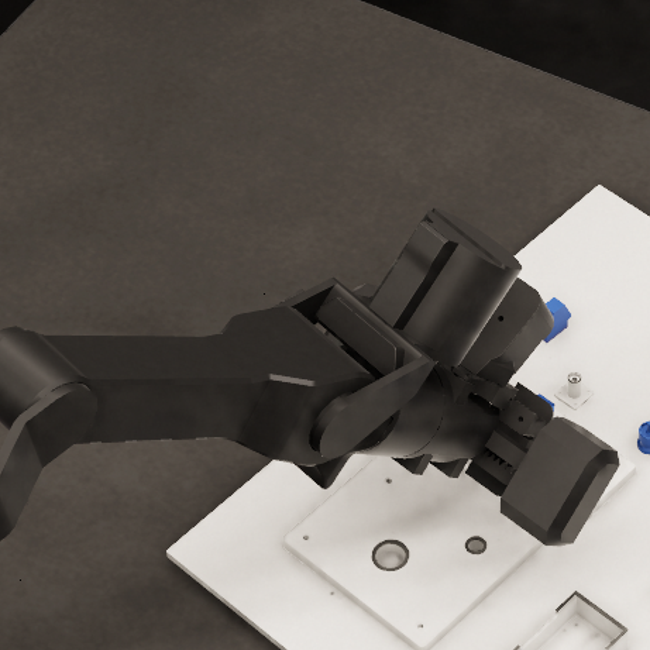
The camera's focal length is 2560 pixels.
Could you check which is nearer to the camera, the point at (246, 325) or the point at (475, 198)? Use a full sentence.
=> When the point at (246, 325) and the point at (475, 198) are compared by distance to the camera, the closer is the point at (246, 325).
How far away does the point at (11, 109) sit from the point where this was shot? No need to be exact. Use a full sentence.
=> The point at (11, 109) has a depth from the camera of 173 cm.
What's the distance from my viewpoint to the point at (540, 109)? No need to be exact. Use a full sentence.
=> In this image, the depth of the point at (540, 109) is roughly 170 cm.
